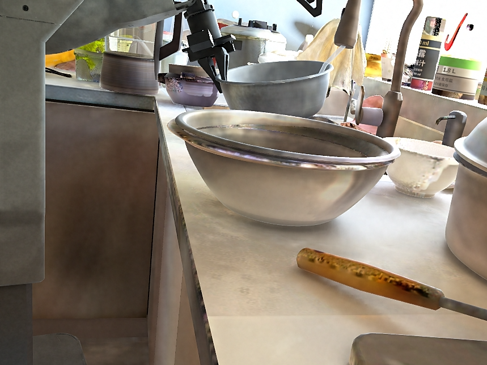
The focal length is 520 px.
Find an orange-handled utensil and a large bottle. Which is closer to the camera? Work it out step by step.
Orange-handled utensil: at (317, 262), depth: about 45.0 cm
Large bottle: at (466, 37), depth: about 118.1 cm
Comparison: 45.0 < 118.1
Closer to the camera: orange-handled utensil
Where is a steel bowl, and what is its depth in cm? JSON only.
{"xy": [256, 170], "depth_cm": 49.9}
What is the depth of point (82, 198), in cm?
148.0
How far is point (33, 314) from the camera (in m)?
1.56
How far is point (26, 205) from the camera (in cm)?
81.0
